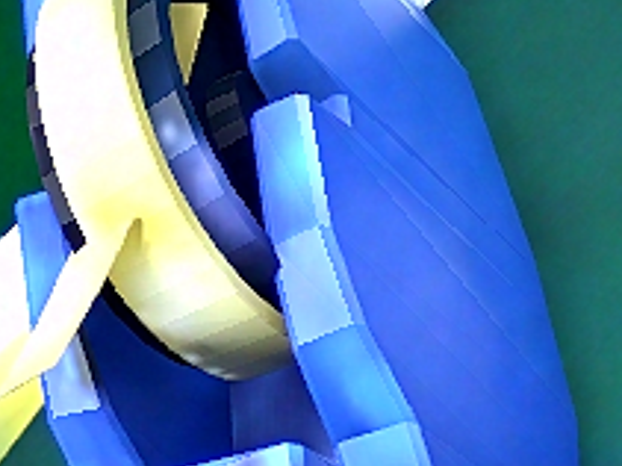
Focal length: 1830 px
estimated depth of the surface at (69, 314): 31 cm
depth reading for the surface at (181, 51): 33 cm
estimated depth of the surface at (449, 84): 41 cm
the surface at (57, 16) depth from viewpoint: 33 cm
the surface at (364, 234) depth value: 33 cm
